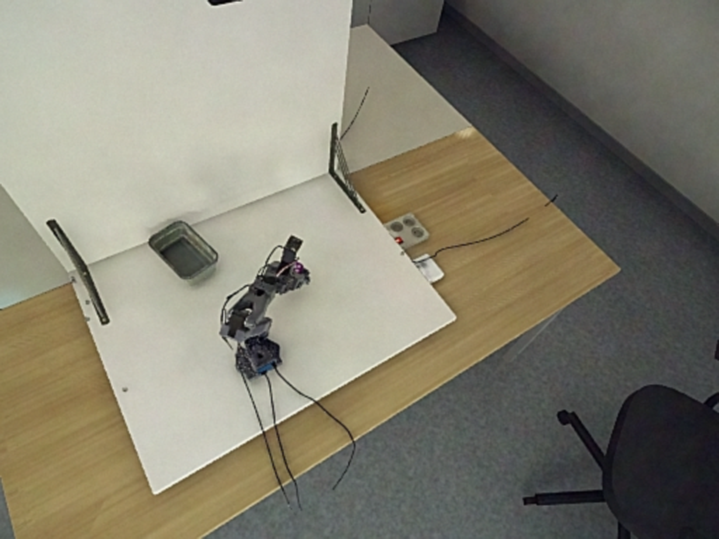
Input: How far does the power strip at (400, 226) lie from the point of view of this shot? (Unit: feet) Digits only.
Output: 4.6
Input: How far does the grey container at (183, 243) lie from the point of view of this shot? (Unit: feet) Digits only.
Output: 4.2
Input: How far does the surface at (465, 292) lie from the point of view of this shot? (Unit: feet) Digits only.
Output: 4.3
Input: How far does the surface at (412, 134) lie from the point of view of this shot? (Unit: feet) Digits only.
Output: 5.4
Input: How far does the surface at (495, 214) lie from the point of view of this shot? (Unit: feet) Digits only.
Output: 4.9
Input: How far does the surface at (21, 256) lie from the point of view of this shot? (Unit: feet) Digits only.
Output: 4.0
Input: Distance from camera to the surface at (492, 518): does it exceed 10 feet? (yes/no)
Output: no
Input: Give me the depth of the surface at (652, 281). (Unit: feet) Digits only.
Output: 7.7
